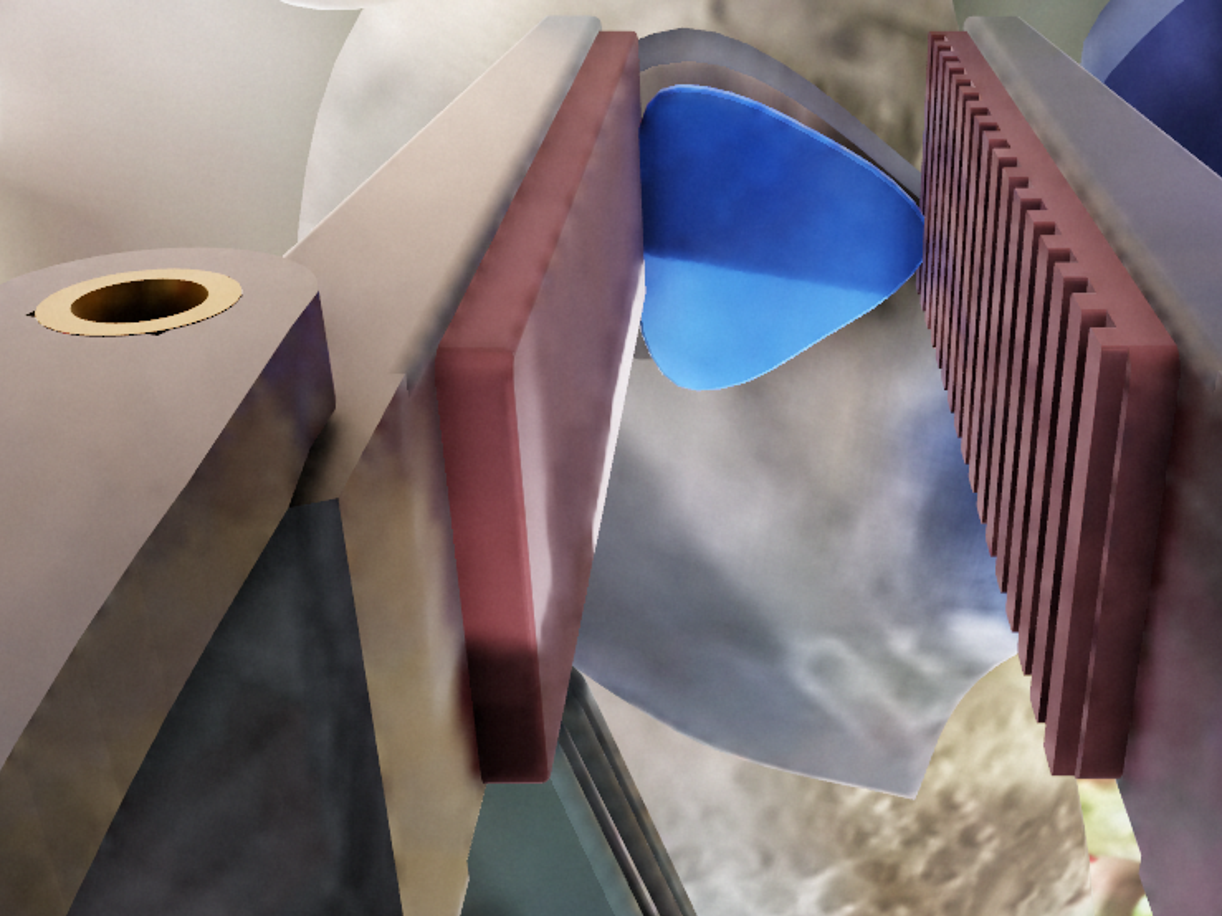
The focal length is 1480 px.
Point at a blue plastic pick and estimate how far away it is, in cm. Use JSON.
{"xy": [718, 207], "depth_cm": 12.1}
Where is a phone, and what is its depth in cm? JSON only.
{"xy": [581, 693], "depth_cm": 15.9}
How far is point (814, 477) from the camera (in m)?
0.140
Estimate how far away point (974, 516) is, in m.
0.143
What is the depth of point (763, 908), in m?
0.191
